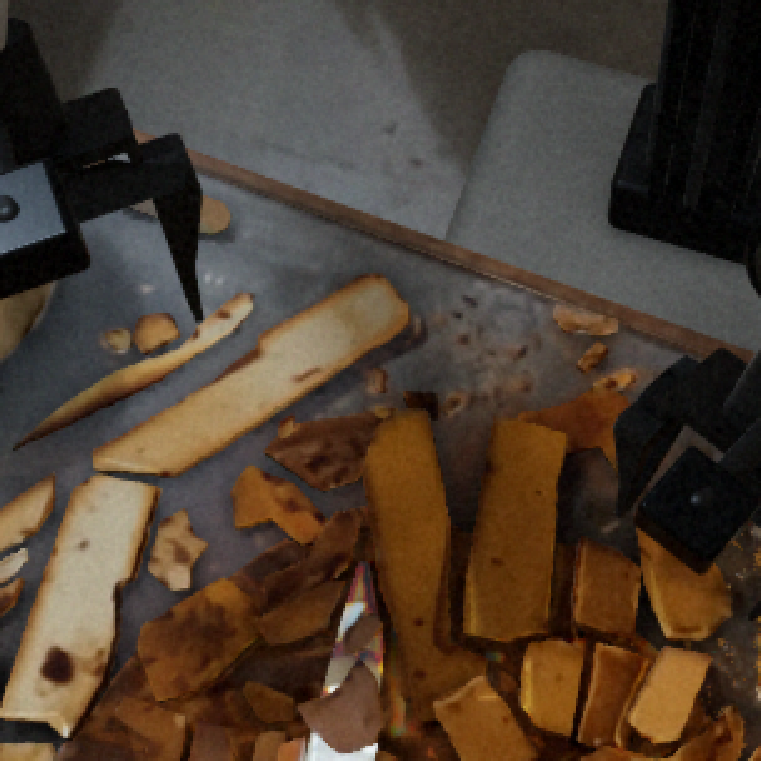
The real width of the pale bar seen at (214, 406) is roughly 3.9 cm.
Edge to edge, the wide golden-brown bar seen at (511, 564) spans 4.5 cm.
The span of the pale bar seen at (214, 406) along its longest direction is 18.5 cm.
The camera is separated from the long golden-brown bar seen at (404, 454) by 89.3 cm.
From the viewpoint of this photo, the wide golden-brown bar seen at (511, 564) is 87.3 cm away.
